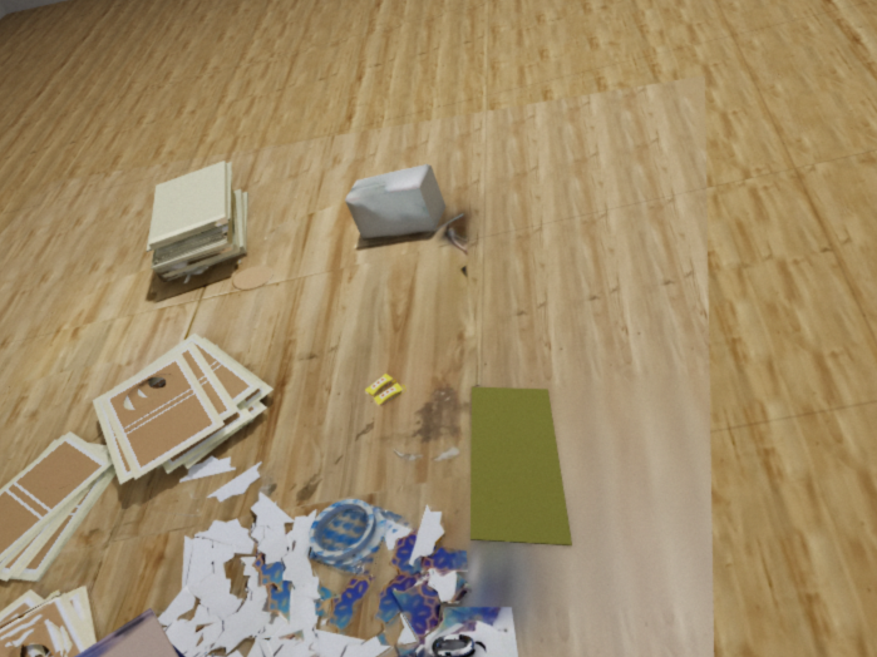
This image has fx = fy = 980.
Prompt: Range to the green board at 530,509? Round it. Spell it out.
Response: Four feet

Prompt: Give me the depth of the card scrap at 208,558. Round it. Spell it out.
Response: Five feet

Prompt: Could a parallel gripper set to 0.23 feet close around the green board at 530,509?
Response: No

